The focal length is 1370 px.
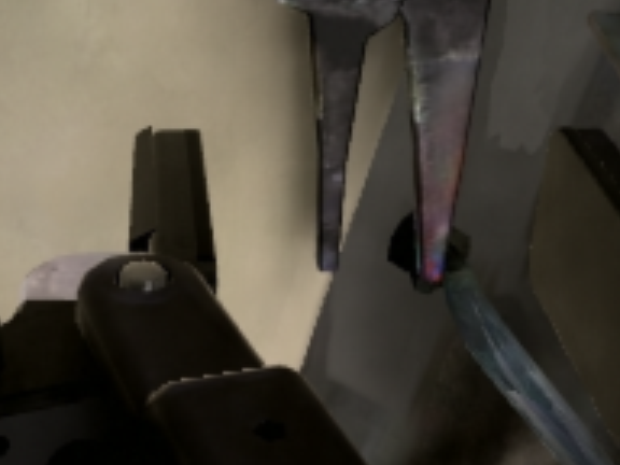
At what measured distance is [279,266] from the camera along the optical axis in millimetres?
224

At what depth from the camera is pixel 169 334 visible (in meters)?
0.114

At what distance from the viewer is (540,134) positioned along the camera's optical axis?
3.959 feet

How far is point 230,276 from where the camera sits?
223 millimetres

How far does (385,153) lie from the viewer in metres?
1.199

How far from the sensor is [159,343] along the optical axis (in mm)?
113

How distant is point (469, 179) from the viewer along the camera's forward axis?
1.222m

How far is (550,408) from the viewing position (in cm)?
118.7

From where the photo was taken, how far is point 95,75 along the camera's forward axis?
0.666 ft

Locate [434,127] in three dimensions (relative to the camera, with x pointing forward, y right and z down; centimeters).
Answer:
(20.3, 1.8, -1.5)
